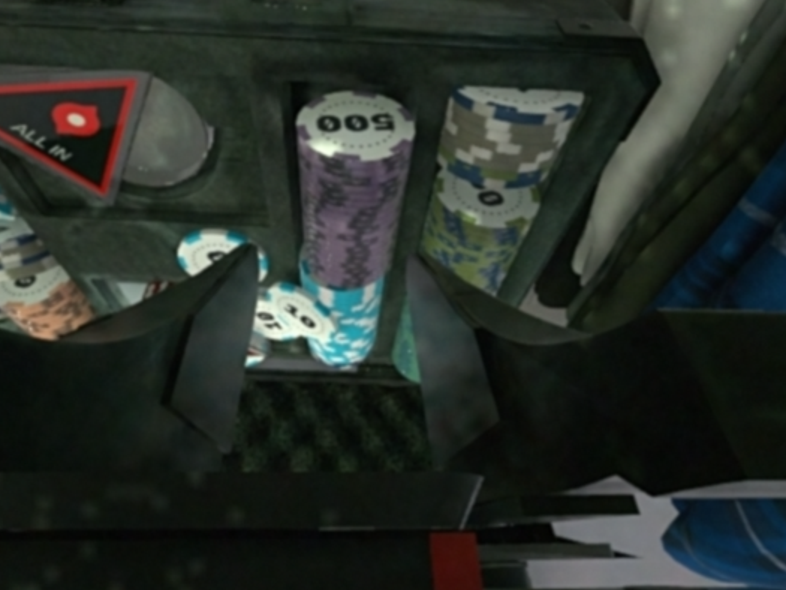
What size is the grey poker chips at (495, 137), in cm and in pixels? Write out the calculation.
True span ≈ 3.6 cm
Endpoints: (442, 135), (564, 141)
Apparent span = √((564 - 442)² + (141 - 135)²) = 122 px
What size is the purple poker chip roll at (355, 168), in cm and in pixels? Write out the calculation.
True span ≈ 7.6 cm
Endpoints: (355, 91), (355, 287)
Apparent span = 287 - 91 = 196 px
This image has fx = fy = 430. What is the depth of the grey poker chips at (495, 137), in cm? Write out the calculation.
Distance from the camera = focal length · true span / apparent span = 430 · 3.6 / 122 = 12.7 cm
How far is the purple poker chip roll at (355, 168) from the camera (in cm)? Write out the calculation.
Distance from the camera = focal length · true span / apparent span = 430 · 7.6 / 196 = 16.7 cm
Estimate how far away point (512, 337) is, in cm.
6.9
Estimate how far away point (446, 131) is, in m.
0.14
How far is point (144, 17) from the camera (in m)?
0.12
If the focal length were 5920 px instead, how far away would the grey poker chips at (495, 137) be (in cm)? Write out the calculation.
Distance from the camera = focal length · true span / apparent span = 5920 · 3.6 / 122 = 174.7 cm
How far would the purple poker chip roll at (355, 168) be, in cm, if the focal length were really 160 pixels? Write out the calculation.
Distance from the camera = focal length · true span / apparent span = 160 · 7.6 / 196 = 6.2 cm
